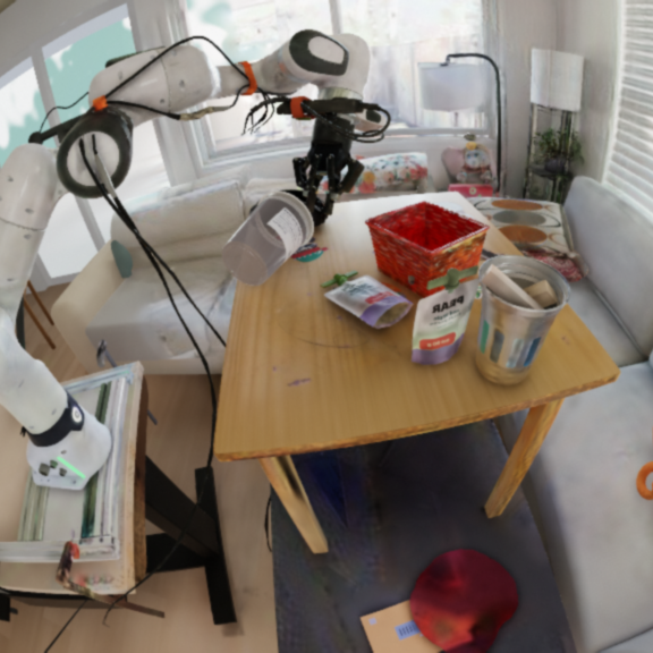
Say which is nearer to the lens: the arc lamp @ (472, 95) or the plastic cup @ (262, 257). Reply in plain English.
Comparing the arc lamp @ (472, 95) and the plastic cup @ (262, 257), the smaller distance from the camera belongs to the plastic cup.
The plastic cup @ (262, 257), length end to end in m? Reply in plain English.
Judging from the image, the plastic cup @ (262, 257) is about 0.169 m long.
